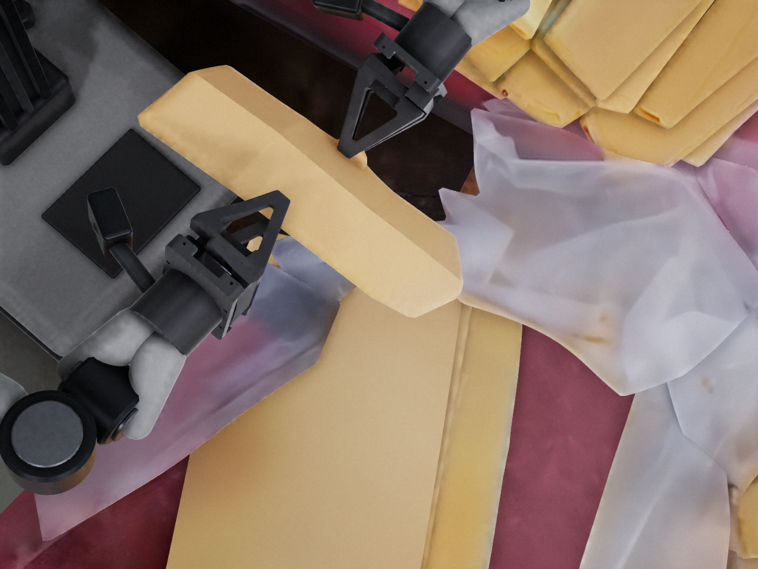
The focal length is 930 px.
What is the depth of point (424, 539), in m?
1.013
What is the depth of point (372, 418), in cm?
106.1
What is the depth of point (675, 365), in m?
1.079
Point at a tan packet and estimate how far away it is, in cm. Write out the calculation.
Location: (427, 269)
Opposite edges: (177, 83), (460, 292)
Span in pixels = √((460 - 177)² + (292 - 83)²) = 352 px
Physical span ≈ 29.9 cm
Depth = focal length × physical span / span in pixels = 930 × 29.9 / 352 = 79.0 cm
